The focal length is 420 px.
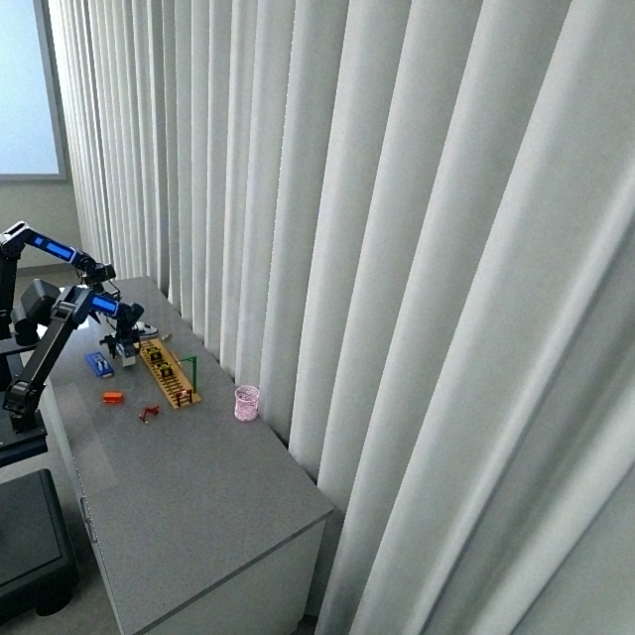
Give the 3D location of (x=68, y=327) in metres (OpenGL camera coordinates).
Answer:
(-0.761, -0.032, -1.289)

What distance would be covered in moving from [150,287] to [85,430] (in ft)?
3.626

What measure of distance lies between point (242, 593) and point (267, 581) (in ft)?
0.308

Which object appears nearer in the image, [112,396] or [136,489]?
[136,489]

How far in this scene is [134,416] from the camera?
151.9 centimetres

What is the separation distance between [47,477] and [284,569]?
1.221m

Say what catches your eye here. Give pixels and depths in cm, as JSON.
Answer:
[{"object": "pink mesh container", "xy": [248, 410], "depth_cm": 155.4}, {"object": "roof", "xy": [96, 362], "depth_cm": 169.8}, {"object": "track", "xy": [171, 388], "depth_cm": 166.2}]

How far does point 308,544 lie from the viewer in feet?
4.498

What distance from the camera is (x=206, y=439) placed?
1474 millimetres

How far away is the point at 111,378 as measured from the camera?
1675mm

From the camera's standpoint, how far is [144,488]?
1272 mm

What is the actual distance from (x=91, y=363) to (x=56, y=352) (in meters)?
0.483

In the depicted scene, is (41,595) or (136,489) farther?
(41,595)

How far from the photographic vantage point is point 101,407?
5.034 ft

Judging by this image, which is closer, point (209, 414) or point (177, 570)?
point (177, 570)

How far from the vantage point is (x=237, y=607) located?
4.165ft

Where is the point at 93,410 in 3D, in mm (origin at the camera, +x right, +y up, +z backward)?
(-805, -334, -1516)

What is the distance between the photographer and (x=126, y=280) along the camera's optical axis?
240.9cm
